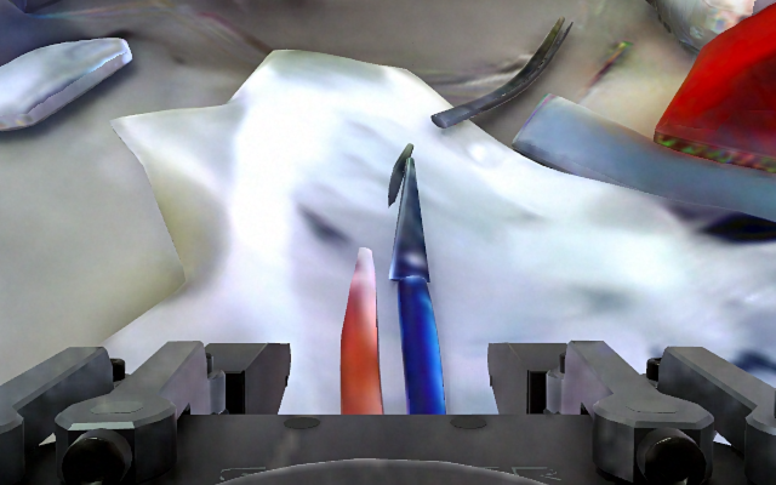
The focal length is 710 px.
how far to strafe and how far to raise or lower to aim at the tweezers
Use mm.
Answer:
Shift 58 millimetres to the right and 91 millimetres up.
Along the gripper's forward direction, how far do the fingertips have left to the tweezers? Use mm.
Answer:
That'd be 106 millimetres.
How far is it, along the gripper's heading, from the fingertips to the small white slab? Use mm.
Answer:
Roughly 79 millimetres ahead of the tips.
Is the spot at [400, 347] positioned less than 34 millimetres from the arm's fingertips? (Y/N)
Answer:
Y
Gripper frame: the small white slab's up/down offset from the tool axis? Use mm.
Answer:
Should be 91 millimetres up.
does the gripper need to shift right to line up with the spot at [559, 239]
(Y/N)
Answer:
Y
